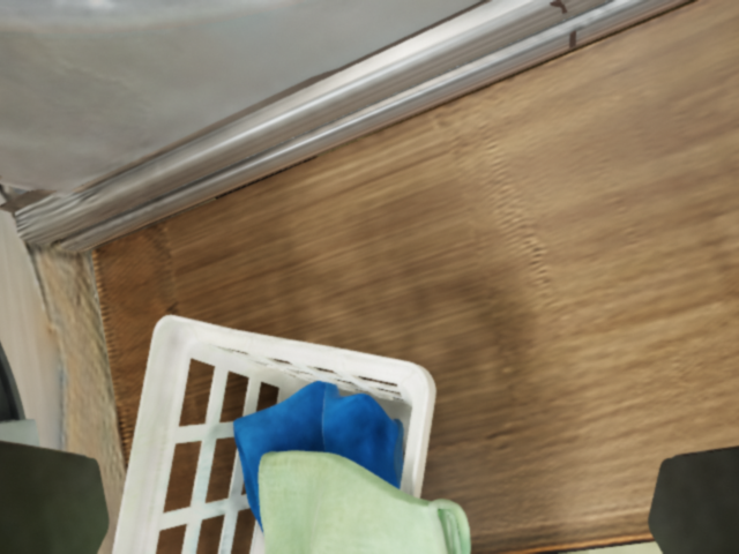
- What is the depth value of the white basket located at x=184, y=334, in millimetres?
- 218 millimetres from the camera.
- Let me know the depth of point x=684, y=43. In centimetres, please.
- Around 21.7 centimetres.
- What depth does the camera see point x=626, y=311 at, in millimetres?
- Its depth is about 216 millimetres.
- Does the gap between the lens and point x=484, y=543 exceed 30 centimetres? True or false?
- False.
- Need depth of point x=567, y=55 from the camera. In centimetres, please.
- Somewhere near 23.1 centimetres.
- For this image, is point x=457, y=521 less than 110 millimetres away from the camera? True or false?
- False.
